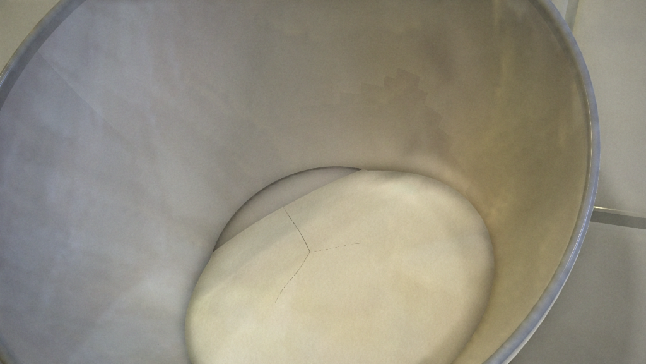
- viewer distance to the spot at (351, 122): 29.8 centimetres.
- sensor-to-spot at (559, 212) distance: 24.3 centimetres.
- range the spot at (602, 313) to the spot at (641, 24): 7.7 centimetres.
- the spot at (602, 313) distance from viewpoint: 27.6 centimetres.
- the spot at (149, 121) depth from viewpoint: 29.0 centimetres.
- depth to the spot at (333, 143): 30.2 centimetres.
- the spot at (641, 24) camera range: 30.8 centimetres.
